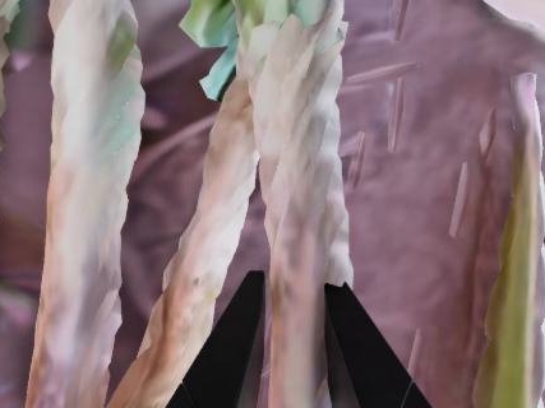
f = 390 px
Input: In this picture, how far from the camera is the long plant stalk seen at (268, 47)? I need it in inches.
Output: 3.8
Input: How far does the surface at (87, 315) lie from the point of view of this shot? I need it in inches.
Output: 4.7
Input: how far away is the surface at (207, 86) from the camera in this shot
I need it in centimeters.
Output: 12.8
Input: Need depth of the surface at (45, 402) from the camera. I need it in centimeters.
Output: 11.4
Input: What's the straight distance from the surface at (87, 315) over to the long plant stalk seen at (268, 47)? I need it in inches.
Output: 3.7
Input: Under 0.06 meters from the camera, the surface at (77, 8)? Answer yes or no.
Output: No.
